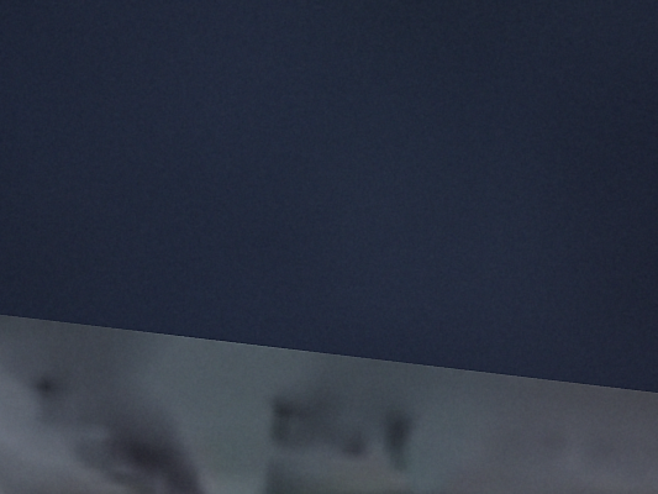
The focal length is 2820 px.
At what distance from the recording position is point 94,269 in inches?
21.06

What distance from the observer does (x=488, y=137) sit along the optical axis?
53.3 centimetres

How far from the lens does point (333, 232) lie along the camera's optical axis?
53.7 cm

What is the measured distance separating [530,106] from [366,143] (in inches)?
1.25

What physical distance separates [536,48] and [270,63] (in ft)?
0.164

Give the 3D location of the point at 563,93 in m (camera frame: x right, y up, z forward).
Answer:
(0.044, 0.029, 0.532)

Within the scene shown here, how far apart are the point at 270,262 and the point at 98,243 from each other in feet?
0.109

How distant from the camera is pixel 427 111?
0.530 m

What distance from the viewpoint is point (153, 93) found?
524mm

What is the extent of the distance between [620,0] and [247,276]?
8.8cm

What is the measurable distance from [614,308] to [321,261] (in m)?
0.058

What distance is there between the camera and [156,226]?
0.533 metres

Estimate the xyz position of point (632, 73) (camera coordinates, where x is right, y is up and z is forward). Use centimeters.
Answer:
(5.7, 3.3, 53.2)

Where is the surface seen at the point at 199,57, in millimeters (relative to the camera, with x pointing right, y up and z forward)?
(-24, 35, 522)

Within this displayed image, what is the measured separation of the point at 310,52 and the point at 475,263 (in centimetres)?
5.4

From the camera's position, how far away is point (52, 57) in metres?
0.519

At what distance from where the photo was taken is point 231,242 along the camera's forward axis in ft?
1.757

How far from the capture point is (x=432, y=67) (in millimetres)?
527
